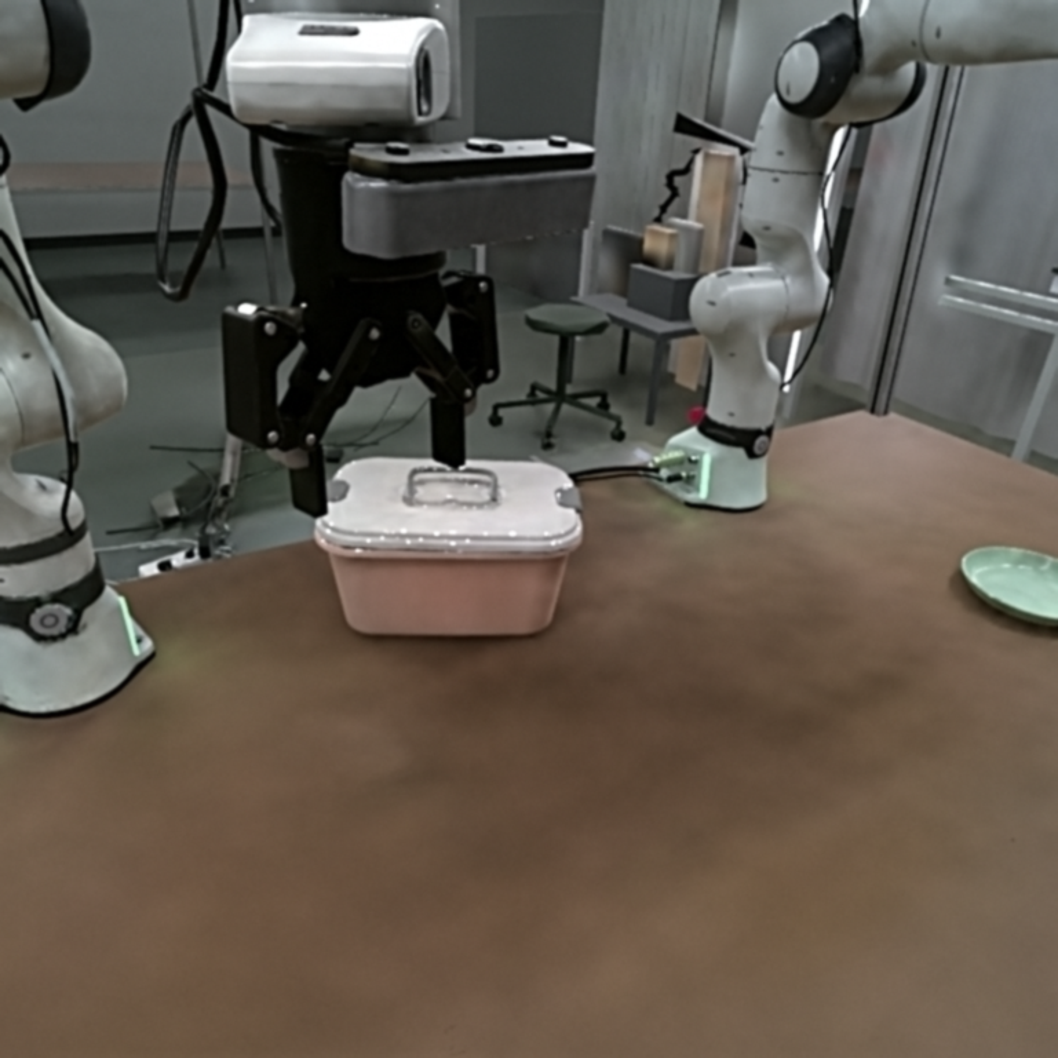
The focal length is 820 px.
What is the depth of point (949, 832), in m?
0.822
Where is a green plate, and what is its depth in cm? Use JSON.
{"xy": [991, 572], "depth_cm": 126.5}
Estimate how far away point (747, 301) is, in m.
1.226
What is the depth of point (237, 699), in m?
0.943
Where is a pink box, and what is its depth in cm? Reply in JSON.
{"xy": [378, 606], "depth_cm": 102.7}
